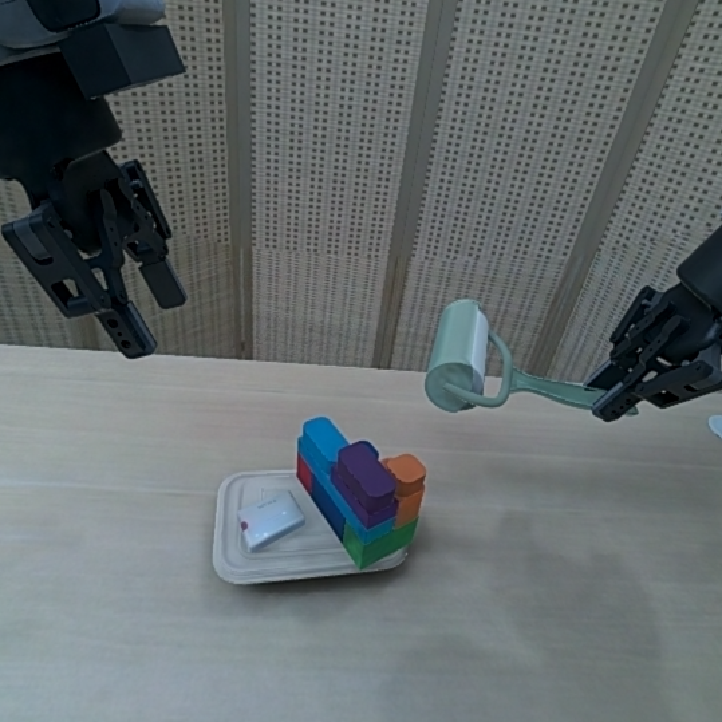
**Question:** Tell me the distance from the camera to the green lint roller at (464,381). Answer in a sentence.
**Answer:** Looking through the camera, the green lint roller at (464,381) is about 408 mm away.

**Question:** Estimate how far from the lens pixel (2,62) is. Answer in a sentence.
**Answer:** From where the picture was taken, pixel (2,62) is about 236 mm away.

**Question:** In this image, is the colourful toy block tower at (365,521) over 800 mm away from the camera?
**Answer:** No

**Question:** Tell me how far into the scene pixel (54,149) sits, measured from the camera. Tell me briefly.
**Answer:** From the lens, pixel (54,149) is about 261 mm away.

